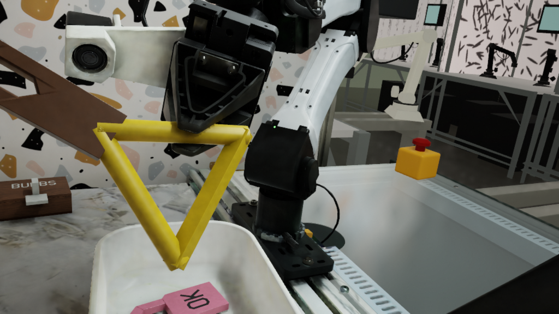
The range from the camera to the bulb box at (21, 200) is 58.5 centimetres.
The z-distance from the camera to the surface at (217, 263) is 50.8 centimetres.
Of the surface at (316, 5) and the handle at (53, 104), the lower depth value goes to the handle at (53, 104).
